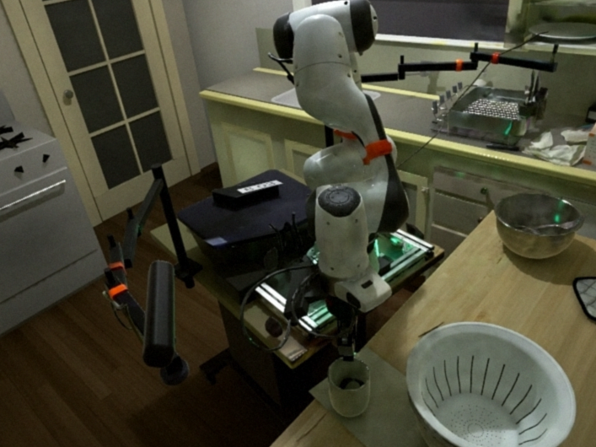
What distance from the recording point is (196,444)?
1956 millimetres

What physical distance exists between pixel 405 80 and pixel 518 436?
80.17 inches

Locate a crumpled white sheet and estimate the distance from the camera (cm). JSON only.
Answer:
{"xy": [559, 156], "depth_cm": 176.1}

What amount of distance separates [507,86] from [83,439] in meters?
2.438

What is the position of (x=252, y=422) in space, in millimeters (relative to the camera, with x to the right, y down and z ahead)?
(-192, 835, 2014)

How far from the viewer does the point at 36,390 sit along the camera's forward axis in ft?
7.397

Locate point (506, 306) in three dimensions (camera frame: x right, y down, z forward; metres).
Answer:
(0.506, 0.202, 1.179)

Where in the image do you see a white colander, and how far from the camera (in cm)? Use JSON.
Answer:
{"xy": [457, 419], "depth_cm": 92.8}

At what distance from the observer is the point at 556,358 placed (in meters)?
1.040

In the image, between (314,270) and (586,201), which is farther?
(586,201)

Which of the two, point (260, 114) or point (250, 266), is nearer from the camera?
point (250, 266)

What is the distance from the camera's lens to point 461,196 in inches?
81.54

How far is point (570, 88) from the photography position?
80.88 inches

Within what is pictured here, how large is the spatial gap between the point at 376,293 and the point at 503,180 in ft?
4.390

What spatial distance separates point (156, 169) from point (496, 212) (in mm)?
936

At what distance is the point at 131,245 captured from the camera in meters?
1.012

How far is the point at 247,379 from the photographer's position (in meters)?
2.015

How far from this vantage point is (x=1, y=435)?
2.069 meters

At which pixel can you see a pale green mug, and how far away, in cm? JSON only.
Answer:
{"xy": [353, 405], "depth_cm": 92.3}

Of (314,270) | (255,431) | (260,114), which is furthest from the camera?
(260,114)
